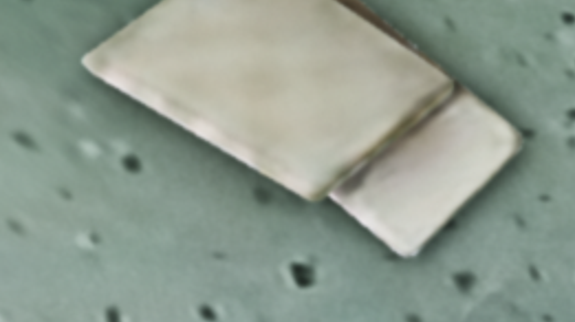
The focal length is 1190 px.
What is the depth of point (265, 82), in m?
0.52
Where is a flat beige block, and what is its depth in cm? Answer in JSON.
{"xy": [324, 102], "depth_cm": 51.6}
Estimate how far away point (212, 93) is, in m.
0.52
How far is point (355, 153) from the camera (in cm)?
51.2
